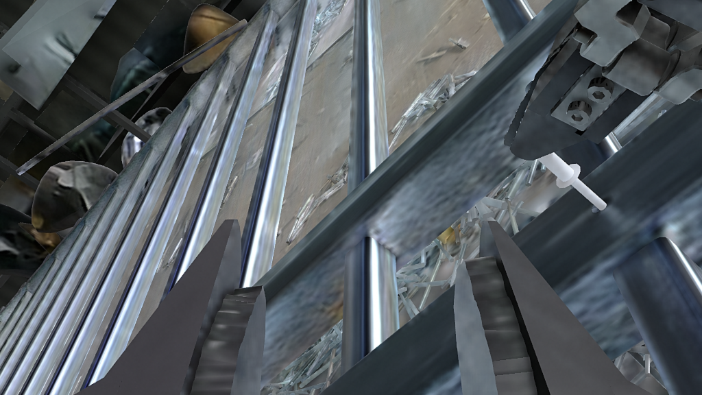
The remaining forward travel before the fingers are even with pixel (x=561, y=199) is 13.7 centimetres.
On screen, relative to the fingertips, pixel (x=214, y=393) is lower.
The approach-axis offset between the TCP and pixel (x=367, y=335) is 15.8 centimetres.
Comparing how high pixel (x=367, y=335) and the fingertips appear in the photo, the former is lower.
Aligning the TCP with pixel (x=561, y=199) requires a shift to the right.
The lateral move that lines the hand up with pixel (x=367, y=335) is 0.6 centimetres right.
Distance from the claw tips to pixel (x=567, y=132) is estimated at 12.7 centimetres.
